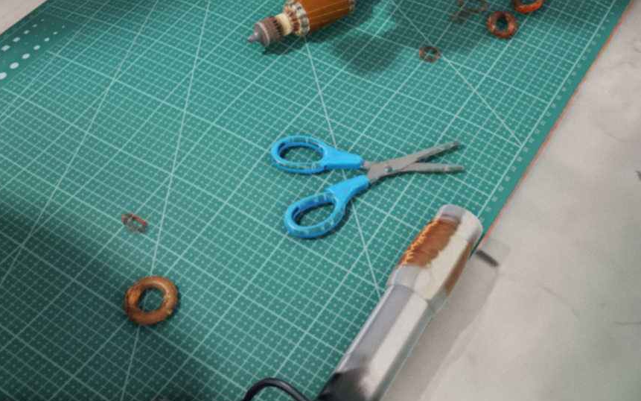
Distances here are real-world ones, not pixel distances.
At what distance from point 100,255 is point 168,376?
10.7 cm

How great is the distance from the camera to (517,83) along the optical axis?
22.68 inches

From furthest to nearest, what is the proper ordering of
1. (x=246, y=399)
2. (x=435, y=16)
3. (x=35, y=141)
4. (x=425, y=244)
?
(x=435, y=16) > (x=35, y=141) > (x=425, y=244) > (x=246, y=399)

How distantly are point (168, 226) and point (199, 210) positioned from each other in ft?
0.081

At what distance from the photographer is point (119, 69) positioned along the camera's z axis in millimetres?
606

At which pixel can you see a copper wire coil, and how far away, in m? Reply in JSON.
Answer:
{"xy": [144, 317], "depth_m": 0.468}

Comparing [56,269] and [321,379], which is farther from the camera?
[56,269]

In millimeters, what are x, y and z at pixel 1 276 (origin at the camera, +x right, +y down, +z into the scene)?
(-219, 52, 494)

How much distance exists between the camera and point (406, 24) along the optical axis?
624mm

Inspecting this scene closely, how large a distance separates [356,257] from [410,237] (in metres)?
0.040

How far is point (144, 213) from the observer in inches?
20.52

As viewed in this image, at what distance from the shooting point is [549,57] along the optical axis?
0.594m

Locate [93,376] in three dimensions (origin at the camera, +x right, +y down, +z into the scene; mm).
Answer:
(-141, 109, 448)

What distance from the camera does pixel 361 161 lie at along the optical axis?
0.527 m

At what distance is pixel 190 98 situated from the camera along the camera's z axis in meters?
0.579

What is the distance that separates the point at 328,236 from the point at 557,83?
229mm

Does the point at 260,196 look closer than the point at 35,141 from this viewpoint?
Yes

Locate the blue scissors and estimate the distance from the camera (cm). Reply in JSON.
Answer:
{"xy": [400, 165], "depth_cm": 52.6}

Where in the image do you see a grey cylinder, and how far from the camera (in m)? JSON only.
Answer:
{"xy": [438, 251], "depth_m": 0.449}

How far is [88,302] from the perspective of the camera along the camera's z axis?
0.482 meters

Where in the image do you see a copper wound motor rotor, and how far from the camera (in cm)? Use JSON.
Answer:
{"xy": [312, 6], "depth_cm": 59.8}
